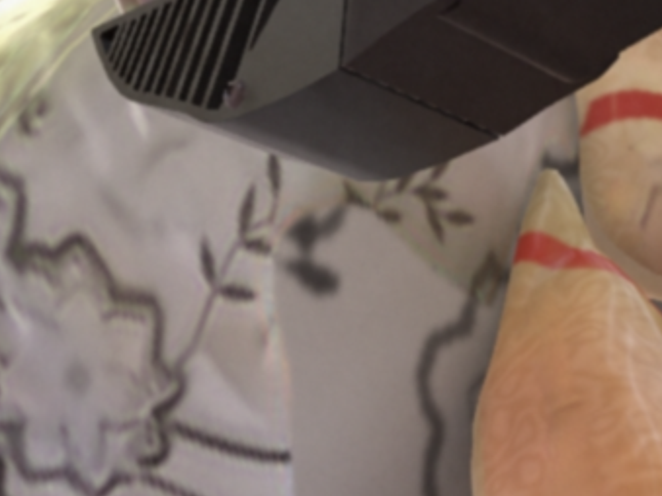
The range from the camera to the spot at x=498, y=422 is 356 mm.
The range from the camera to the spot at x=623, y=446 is 321 mm.
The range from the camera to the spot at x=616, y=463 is 317 mm.
